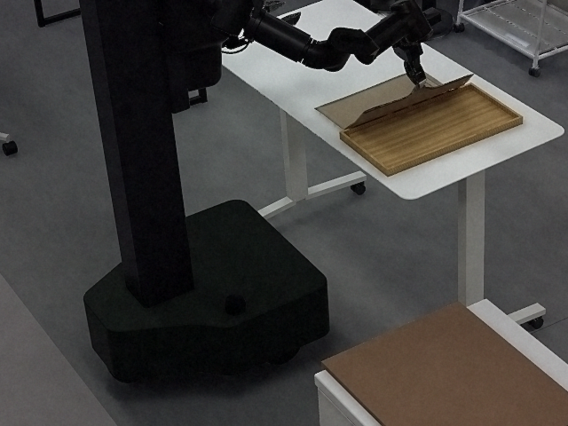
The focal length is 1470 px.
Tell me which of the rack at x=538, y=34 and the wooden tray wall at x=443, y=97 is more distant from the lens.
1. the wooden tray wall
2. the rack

2

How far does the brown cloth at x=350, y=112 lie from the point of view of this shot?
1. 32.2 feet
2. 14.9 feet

2

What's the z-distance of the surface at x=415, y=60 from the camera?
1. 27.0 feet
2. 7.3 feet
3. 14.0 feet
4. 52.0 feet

3

